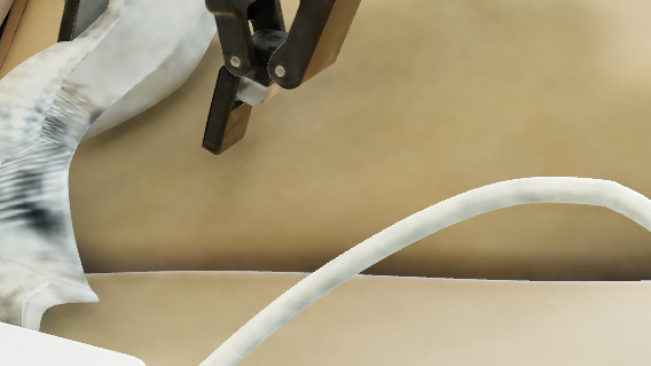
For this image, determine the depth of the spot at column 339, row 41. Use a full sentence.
Looking through the camera, the spot at column 339, row 41 is about 44.3 inches away.
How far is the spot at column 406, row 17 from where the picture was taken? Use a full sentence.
The camera is separated from the spot at column 406, row 17 by 48.0 inches.
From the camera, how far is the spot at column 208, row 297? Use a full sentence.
From the lens, the spot at column 208, row 297 is about 43.6 inches away.
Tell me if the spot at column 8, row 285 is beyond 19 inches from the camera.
Yes
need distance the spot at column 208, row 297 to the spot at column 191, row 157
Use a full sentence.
In the real scene, the spot at column 208, row 297 and the spot at column 191, row 157 are separated by 3.5 inches, point to point.
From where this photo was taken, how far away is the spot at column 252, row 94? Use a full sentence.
The depth of the spot at column 252, row 94 is 44.7 inches.
